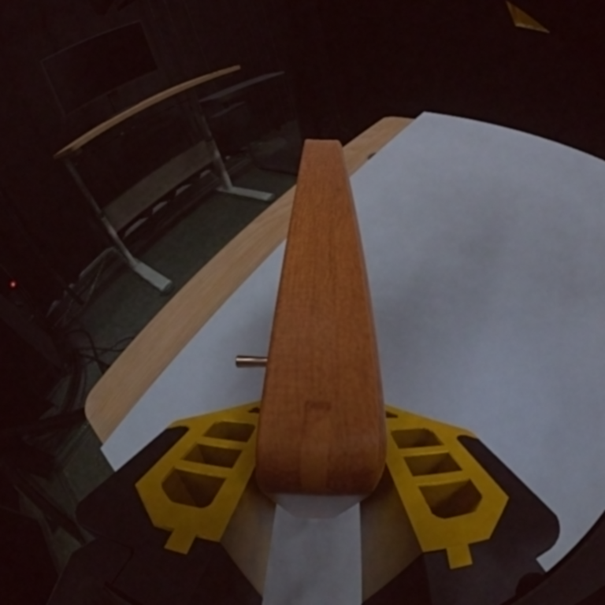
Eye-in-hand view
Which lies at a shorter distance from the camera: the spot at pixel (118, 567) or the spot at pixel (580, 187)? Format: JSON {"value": "spot at pixel (118, 567)"}
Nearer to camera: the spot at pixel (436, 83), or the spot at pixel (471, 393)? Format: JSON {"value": "spot at pixel (471, 393)"}
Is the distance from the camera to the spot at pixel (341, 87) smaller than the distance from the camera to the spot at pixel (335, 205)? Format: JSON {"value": false}
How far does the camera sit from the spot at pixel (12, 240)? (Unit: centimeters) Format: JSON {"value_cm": 109.2}
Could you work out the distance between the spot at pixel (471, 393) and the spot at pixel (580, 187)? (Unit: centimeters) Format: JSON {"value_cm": 41.1}
